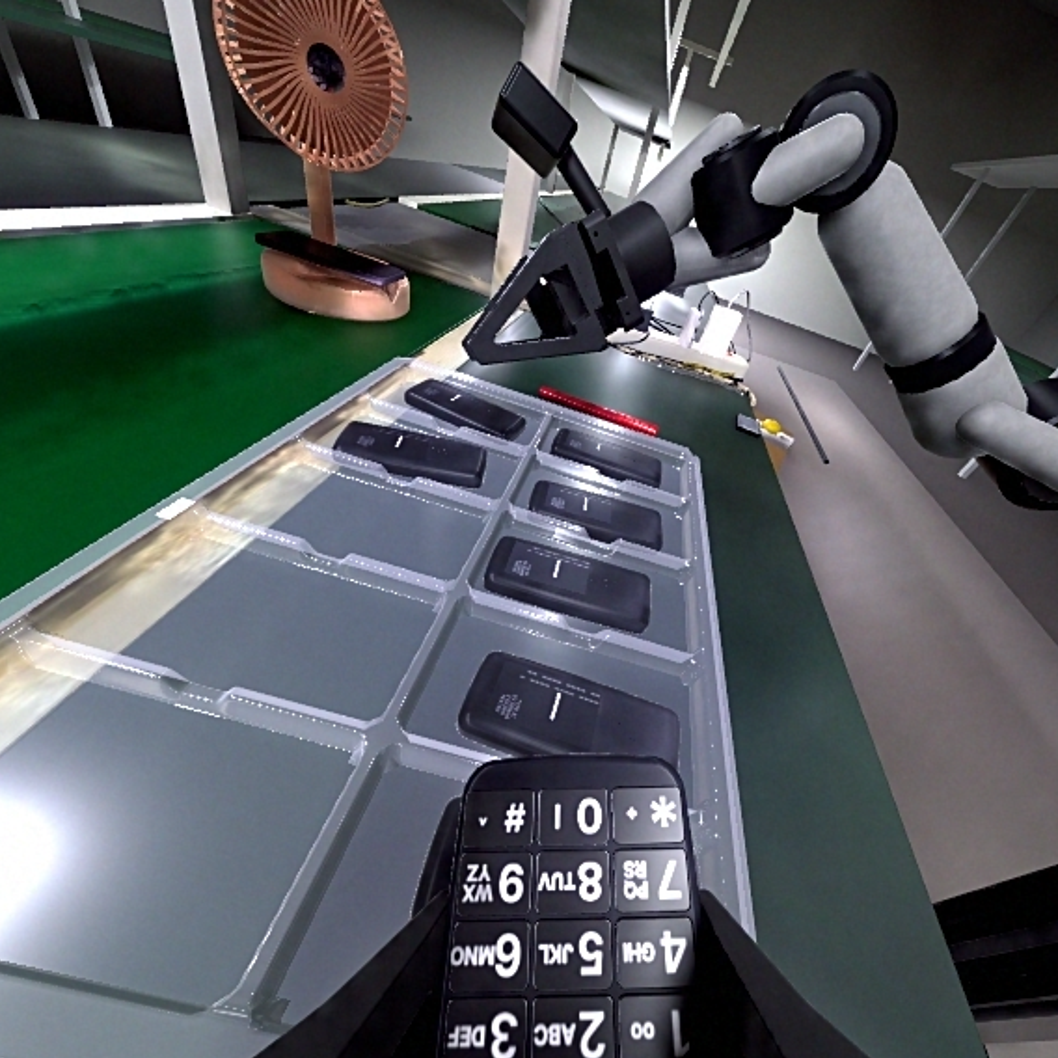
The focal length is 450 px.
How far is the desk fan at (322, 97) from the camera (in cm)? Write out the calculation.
True size ≈ 16.4 cm
Edge pixels: (266, 126), (402, 58)
Size in the image = √((402 - 266)² + (126 - 58)²) = 152 px
Depth = focal length · true size / size in the image = 450 · 16.4 / 152 = 48.6 cm
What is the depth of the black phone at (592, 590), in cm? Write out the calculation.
True size ≈ 10.8 cm
Edge pixels: (488, 560), (651, 607)
Size in the image = √((651 - 488)² + (607 - 560)²) = 170 px
Depth = focal length · true size / size in the image = 450 · 10.8 / 170 = 28.6 cm
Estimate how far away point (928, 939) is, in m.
0.205
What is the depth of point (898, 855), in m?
0.231
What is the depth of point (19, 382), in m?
0.310
